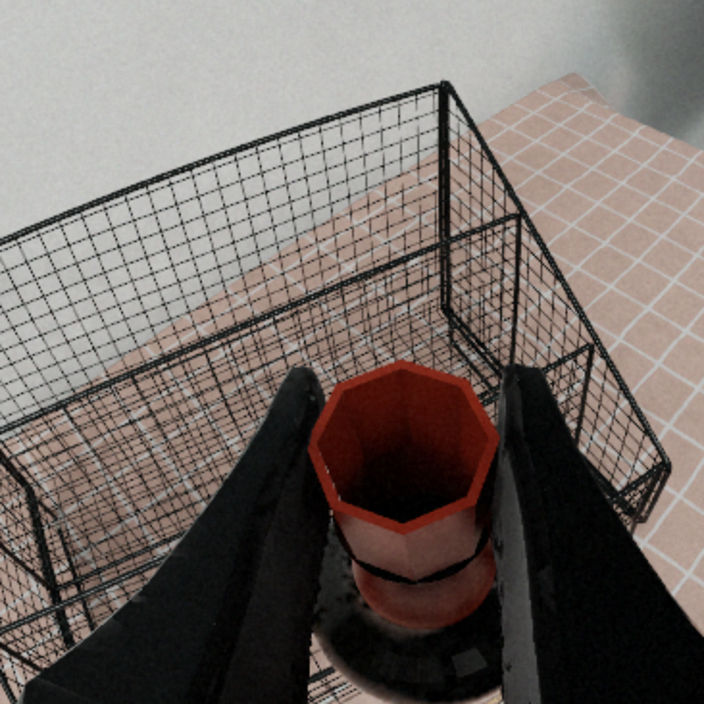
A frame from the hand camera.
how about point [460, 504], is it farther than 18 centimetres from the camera No
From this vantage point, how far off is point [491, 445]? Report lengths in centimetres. 9.0 centimetres
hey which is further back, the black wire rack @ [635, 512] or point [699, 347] Point [699, 347]
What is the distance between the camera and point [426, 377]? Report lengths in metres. 0.097 metres
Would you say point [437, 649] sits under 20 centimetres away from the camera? Yes
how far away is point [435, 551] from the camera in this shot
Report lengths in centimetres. 9.6 centimetres
